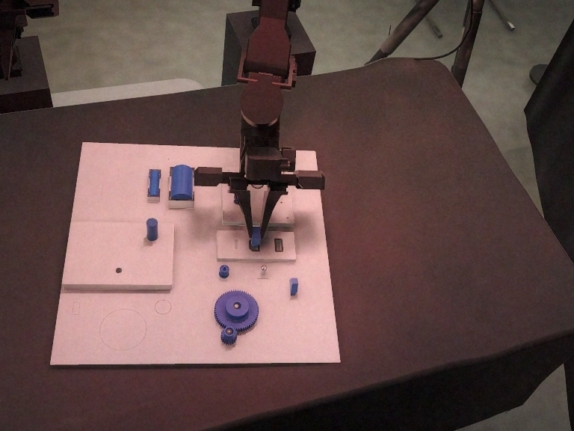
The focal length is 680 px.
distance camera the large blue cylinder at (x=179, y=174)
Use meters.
The large blue cylinder at (x=179, y=174) appears at a camera distance of 1.0 meters.
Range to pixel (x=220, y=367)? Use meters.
From where the picture was taken, pixel (x=220, y=367) is about 0.9 meters away.
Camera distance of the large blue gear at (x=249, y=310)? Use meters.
Seen from the camera, the large blue gear at (x=249, y=310) lies at a depth of 0.9 meters.
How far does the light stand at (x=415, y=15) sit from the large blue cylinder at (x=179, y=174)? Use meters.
The distance from the large blue cylinder at (x=179, y=174) to the light stand at (x=415, y=15) is 0.7 meters.
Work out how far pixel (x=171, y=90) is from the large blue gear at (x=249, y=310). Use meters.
The large blue gear at (x=249, y=310) lies at a distance from pixel (x=171, y=90) of about 1.1 meters.
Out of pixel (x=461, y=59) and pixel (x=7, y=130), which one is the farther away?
Of pixel (x=461, y=59) and pixel (x=7, y=130), the more distant from the viewpoint is pixel (x=461, y=59).
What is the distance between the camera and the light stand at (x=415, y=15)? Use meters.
The camera is separated from the light stand at (x=415, y=15) by 1.4 meters.
